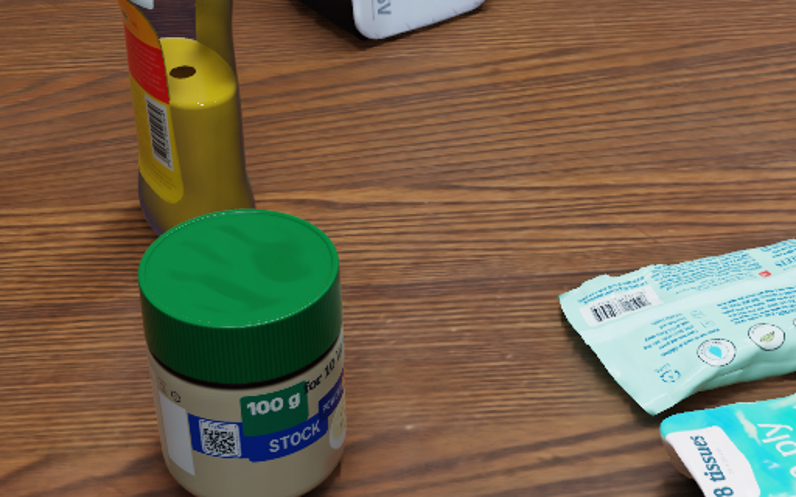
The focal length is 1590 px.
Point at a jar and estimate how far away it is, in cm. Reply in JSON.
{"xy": [297, 412], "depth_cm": 53.0}
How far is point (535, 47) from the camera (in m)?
0.822
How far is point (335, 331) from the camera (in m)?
0.530
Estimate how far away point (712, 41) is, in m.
0.825
